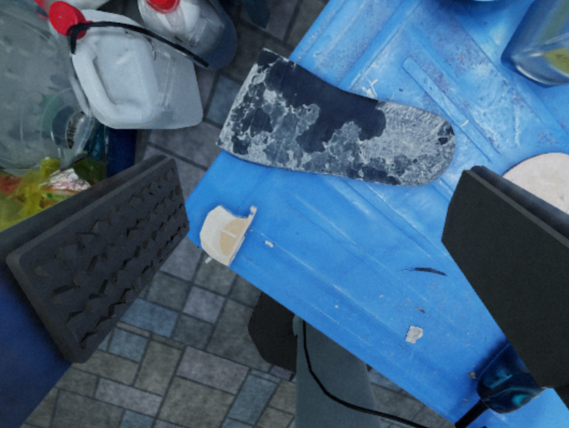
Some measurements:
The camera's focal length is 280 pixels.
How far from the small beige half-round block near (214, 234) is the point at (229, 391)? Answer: around 97.1 centimetres
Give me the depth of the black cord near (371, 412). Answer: around 36.0 centimetres
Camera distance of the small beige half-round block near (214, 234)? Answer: around 29.3 centimetres
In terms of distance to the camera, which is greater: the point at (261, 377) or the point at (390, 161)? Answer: the point at (261, 377)
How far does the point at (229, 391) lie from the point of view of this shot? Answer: around 101.6 centimetres
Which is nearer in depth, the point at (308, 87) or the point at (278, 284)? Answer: the point at (308, 87)
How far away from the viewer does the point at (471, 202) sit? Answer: around 7.1 centimetres
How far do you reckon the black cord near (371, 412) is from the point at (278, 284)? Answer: around 23.3 centimetres
